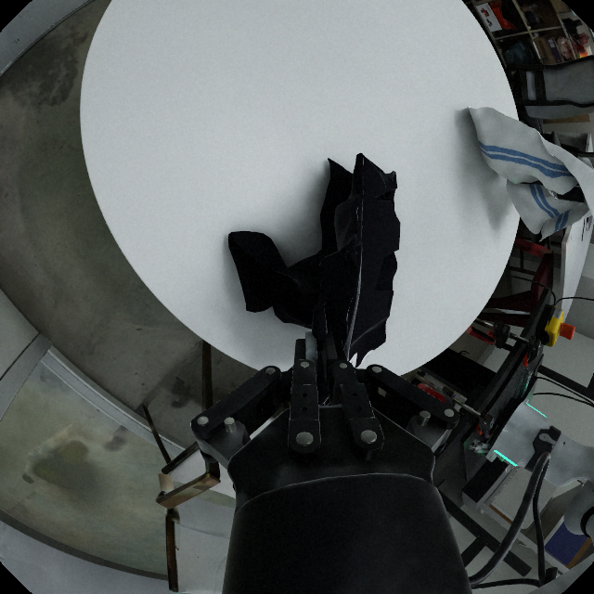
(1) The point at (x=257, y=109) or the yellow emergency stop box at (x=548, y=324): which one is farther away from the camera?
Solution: That would be the yellow emergency stop box at (x=548, y=324).
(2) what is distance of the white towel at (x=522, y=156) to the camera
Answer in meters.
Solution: Roughly 0.295 meters.
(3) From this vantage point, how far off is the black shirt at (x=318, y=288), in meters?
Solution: About 0.280 meters from the camera.
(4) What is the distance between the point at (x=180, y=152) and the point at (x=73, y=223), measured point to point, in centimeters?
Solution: roughly 80.4 centimeters
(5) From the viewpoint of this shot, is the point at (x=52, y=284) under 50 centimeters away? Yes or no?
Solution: No.
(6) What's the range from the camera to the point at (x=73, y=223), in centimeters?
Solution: It's 68.7 centimeters away.
